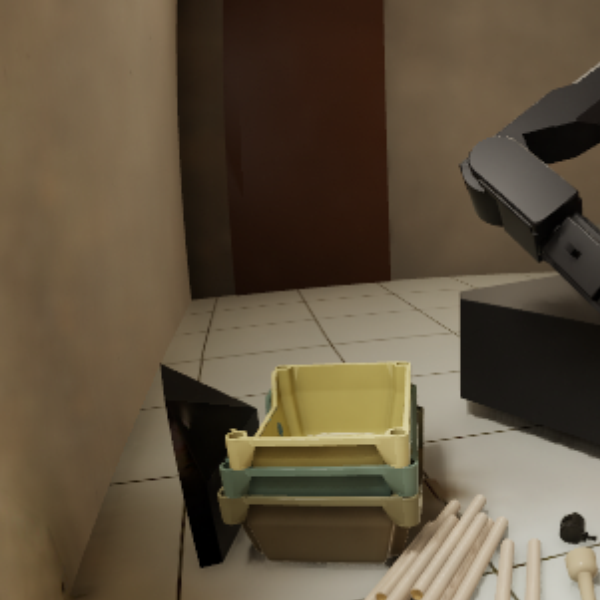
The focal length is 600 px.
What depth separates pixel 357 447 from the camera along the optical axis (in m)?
0.67

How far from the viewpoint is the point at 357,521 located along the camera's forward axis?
2.264 feet

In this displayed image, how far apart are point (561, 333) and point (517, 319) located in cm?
9.9

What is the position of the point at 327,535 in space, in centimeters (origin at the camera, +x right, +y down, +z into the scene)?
(2.9, 29.3, 70.7)

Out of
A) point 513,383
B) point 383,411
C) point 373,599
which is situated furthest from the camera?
point 513,383

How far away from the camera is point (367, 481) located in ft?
2.23

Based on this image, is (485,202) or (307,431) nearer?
(485,202)

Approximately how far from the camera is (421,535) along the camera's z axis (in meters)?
0.75

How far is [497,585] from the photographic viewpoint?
62.3cm

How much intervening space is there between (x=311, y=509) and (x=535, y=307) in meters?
0.58

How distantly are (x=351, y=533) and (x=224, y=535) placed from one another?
198mm

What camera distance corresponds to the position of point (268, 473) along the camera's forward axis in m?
0.69

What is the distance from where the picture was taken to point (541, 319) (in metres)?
0.98

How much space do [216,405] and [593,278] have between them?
1.790ft

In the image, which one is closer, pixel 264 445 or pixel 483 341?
pixel 264 445

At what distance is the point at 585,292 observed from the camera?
2.254 feet

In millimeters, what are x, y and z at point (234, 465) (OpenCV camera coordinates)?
(-83, 196, 698)
